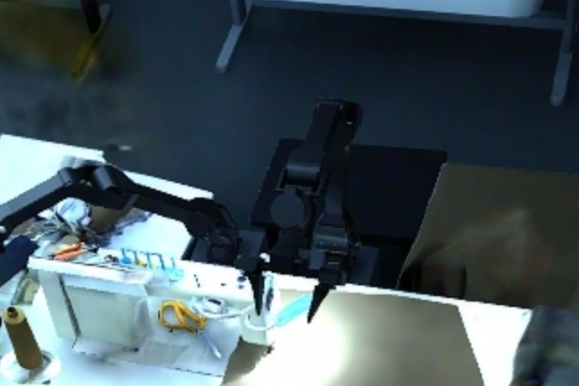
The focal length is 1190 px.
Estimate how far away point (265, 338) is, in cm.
228.7
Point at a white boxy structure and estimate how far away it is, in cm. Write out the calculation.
Location: (85, 307)
Endpoints: (45, 295), (280, 329)
Span in pixels = sqrt((280 - 45)^2 + (329 - 295)^2) = 237 px
Actual span ≈ 47.8 cm
Distance = focal length * actual span / span in pixels = 1190 * 47.8 / 237 = 240.0 cm
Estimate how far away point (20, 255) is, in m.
2.623
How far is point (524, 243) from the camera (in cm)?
267.5
